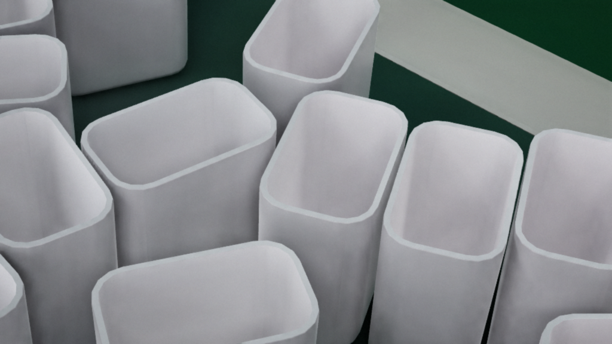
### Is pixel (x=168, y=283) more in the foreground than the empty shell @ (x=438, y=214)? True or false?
true

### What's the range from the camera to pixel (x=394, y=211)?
about 26.3 cm

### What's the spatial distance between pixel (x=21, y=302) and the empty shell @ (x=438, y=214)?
about 11.3 cm

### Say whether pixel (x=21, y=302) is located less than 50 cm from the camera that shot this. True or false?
true

